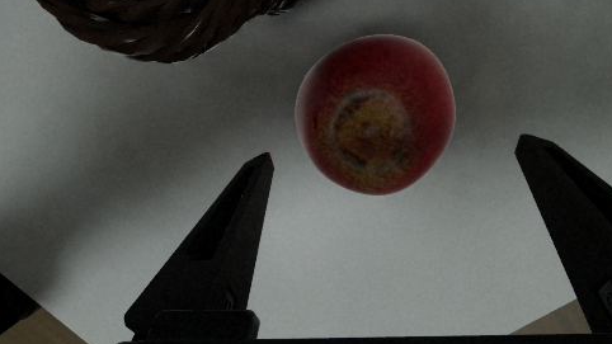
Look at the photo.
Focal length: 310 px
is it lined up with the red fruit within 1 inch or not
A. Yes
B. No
A.
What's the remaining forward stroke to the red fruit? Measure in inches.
0.7 inches
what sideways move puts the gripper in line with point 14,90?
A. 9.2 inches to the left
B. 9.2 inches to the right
A.
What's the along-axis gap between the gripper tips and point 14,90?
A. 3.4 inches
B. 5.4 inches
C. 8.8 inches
A.
